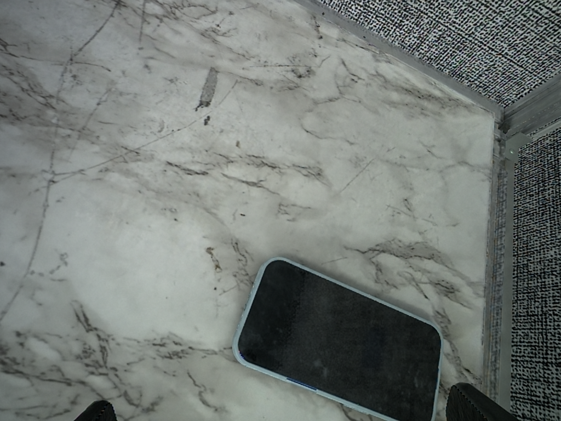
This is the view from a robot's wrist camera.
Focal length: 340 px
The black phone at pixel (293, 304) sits 229mm from the camera.
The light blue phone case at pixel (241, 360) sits 208mm from the camera.
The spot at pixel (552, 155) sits 382mm from the camera.
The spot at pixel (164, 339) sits 208mm from the camera.
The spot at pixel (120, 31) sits 270mm from the camera.
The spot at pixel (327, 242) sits 265mm from the camera.
